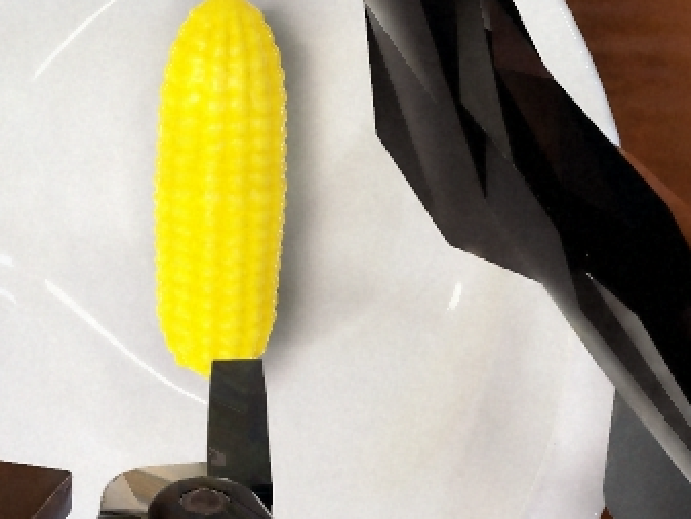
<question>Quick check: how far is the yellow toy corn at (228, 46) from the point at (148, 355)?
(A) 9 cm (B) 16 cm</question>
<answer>(A) 9 cm</answer>
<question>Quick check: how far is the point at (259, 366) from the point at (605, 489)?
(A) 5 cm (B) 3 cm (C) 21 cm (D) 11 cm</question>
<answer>(A) 5 cm</answer>
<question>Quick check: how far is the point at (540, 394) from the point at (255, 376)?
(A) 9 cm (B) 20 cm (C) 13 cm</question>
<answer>(A) 9 cm</answer>
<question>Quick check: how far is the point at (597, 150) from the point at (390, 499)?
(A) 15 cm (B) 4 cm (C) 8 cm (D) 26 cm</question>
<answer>(D) 26 cm</answer>
